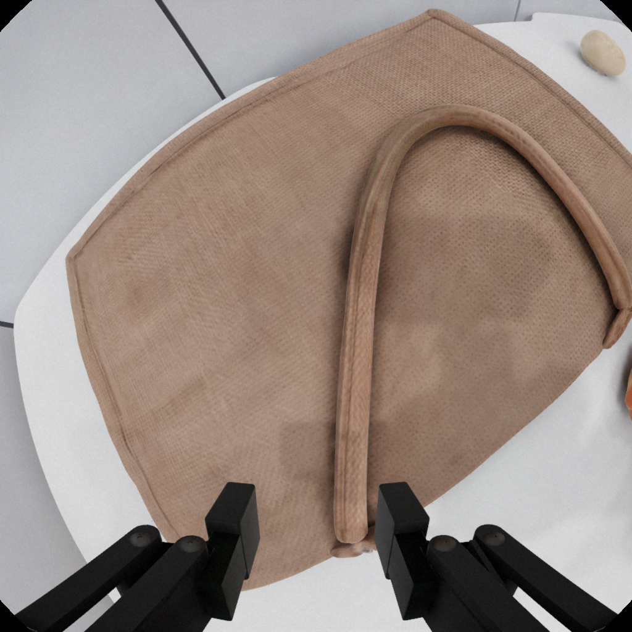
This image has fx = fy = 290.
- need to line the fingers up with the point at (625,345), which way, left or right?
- Right.
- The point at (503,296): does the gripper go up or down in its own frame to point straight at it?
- Up.
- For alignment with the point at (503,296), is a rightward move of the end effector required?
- Yes.
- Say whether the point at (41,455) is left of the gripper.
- Yes.
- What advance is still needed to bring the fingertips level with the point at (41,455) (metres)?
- ~0.131 m.
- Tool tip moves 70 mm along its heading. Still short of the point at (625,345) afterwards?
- No.
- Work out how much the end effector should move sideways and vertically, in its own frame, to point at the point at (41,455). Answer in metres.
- Left by 0.294 m; down by 0.093 m.
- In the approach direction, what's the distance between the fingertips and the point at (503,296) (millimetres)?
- ~48 mm.
